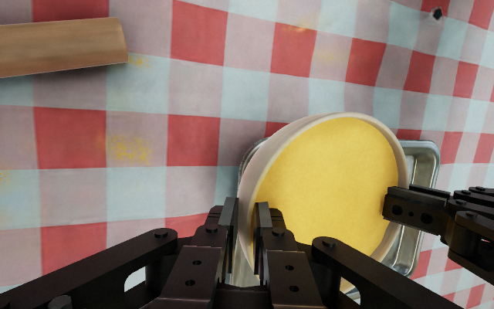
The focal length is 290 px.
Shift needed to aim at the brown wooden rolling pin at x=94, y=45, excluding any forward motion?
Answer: left: 8.5 centimeters; up: 9.0 centimeters
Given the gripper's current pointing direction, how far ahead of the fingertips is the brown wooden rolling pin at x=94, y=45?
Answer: approximately 2.8 centimeters
